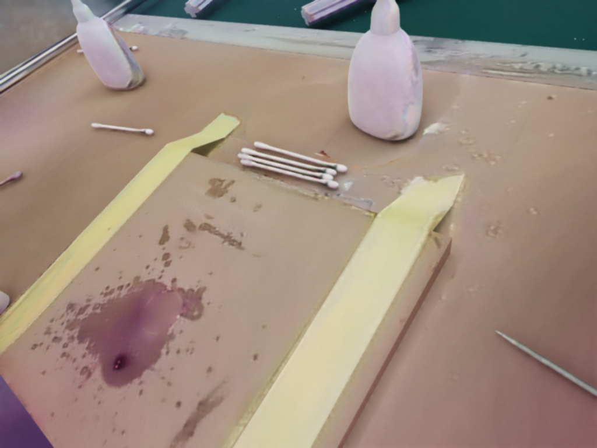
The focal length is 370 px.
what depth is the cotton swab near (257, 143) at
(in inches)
about 9.8 inches

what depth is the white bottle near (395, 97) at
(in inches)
about 7.9 inches

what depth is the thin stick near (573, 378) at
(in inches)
about 5.1 inches

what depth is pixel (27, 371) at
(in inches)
about 6.9 inches

